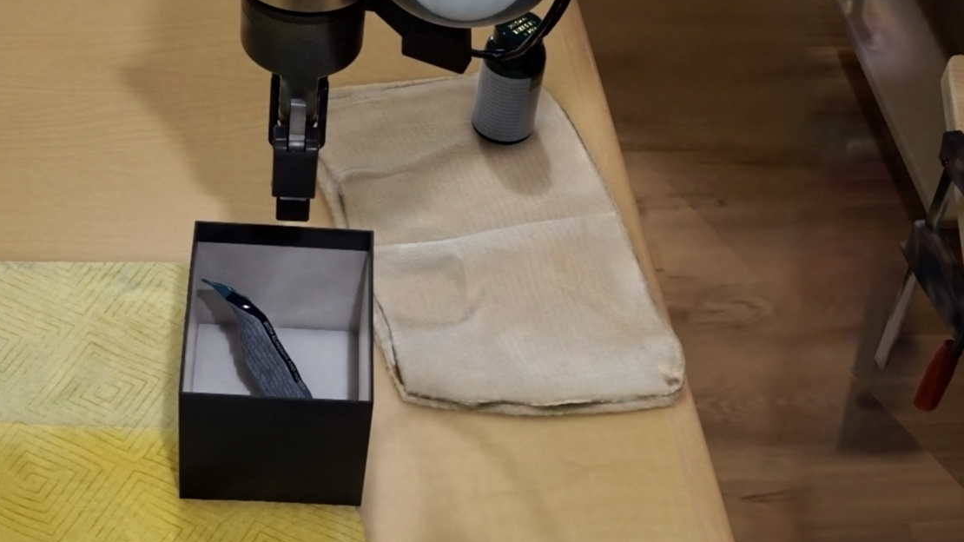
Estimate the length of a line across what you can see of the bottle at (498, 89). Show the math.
True size ≈ 5.0 cm
Edges: (476, 86), (539, 96)
Apparent size = √((539 − 476)² + (96 − 86)²) = 64 px
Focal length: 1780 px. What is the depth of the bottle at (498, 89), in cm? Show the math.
Distance from the camera = focal length × true size / apparent size = 1780 × 5.0 / 64 = 139.1 cm
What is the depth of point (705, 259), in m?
2.477
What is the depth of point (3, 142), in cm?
139.0
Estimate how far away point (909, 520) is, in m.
2.197
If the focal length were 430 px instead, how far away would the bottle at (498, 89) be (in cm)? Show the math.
Distance from the camera = focal length × true size / apparent size = 430 × 5.0 / 64 = 33.6 cm
